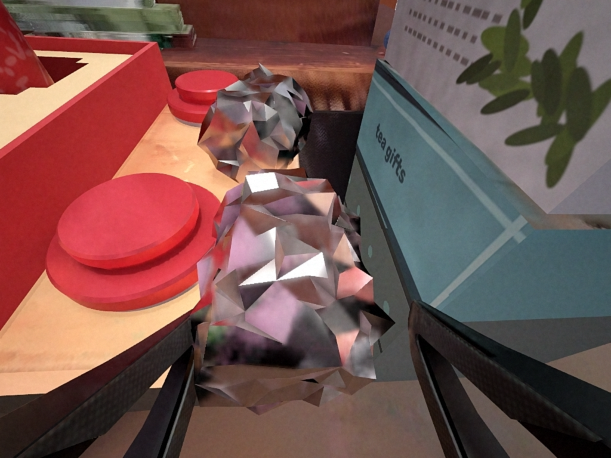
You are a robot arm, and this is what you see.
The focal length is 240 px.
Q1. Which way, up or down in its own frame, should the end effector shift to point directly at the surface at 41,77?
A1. up

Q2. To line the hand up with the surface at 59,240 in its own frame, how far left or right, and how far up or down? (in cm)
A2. left 11.9 cm, up 1.8 cm

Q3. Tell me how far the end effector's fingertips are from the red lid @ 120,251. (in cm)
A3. 9.3 cm

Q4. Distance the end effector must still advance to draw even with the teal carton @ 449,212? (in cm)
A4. 11.0 cm

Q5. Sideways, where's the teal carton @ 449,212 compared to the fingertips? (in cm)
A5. right 11.9 cm

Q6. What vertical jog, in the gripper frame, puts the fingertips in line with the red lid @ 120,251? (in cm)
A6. up 1.4 cm

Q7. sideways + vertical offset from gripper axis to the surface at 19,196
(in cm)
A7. left 15.0 cm, up 3.4 cm

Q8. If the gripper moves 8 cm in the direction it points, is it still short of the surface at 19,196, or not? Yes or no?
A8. no

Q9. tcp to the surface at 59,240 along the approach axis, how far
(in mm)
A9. 36 mm

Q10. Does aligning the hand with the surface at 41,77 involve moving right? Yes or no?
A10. no

